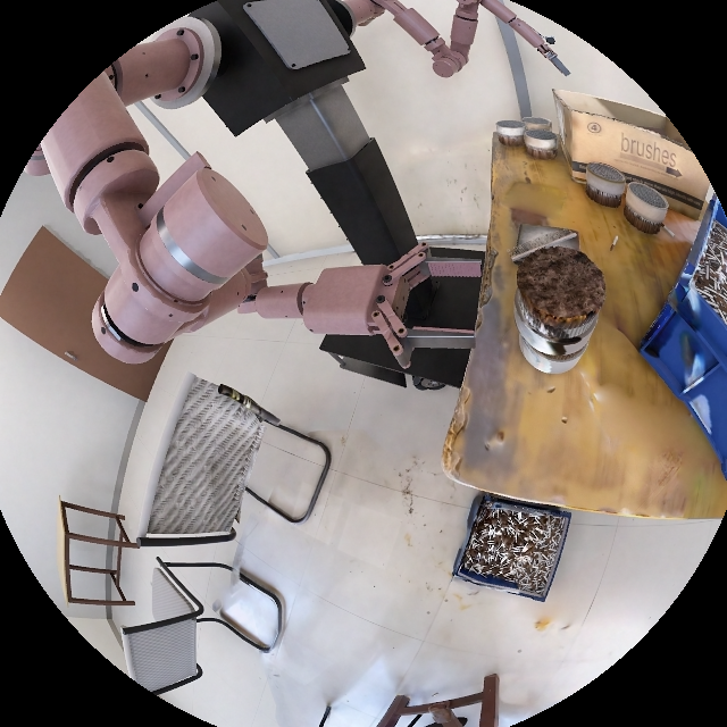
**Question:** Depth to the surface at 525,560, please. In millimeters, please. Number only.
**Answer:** 607

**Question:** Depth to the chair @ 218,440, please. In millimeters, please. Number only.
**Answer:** 615

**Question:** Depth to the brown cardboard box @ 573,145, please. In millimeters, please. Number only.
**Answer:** 274

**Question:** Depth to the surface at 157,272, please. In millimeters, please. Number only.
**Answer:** 109

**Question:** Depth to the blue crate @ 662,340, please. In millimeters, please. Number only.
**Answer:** 159

